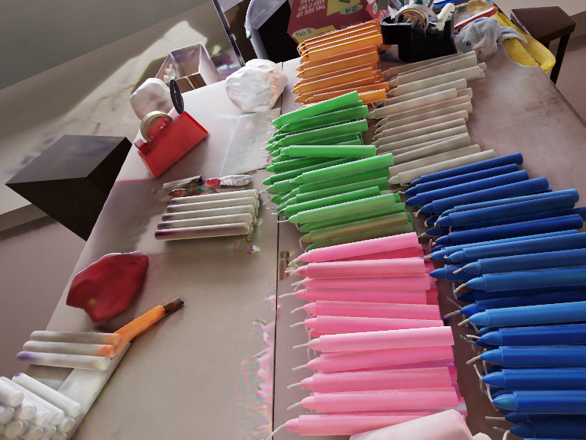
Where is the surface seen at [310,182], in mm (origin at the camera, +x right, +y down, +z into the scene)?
(34, -76, 710)

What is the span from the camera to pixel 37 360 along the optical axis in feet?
2.39

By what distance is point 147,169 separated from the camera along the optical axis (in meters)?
1.03

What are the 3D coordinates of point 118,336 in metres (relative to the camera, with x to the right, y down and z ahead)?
(-0.340, 0.227, 0.691)

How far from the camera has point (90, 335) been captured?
71.3 cm

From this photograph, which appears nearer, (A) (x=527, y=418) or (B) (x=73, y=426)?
(A) (x=527, y=418)

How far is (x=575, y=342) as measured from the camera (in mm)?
416

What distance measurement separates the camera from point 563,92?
65.62 inches

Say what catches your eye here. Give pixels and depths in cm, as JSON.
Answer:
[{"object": "pink candle", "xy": [415, 314], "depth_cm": 50.1}, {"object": "white candle", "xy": [400, 176], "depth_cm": 70.4}, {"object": "packed white candles", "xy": [188, 209], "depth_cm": 81.9}, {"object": "blue candle", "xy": [510, 160], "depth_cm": 64.8}]

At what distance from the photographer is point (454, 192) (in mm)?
624

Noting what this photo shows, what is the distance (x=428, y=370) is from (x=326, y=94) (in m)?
0.65

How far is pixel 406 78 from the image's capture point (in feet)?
2.82

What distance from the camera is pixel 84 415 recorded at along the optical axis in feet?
2.10

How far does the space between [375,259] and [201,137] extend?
0.67m

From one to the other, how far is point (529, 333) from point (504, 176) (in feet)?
0.95

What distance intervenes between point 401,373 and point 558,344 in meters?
0.19

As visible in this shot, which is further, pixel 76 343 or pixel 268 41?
pixel 268 41

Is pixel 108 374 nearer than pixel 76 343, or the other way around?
pixel 108 374
